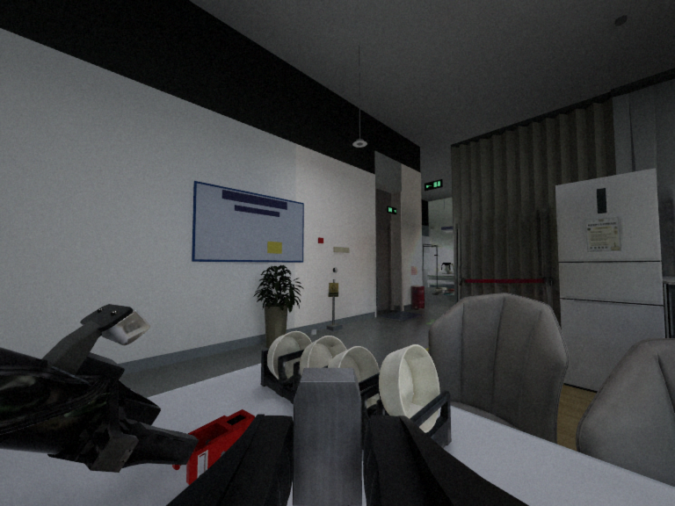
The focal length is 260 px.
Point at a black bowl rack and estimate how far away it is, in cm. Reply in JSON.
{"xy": [289, 386], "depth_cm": 54.0}
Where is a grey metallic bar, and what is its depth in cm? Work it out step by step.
Location: (326, 460)
Edge pixels: (293, 437), (361, 437)
Apparent span = 361 − 293 = 68 px
Actual span ≈ 2.0 cm
Distance from the camera = focal length × actual span ÷ apparent span = 260 × 2.0 ÷ 68 = 7.6 cm
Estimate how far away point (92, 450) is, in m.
0.187
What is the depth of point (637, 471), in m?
0.389
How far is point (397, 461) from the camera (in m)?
0.062
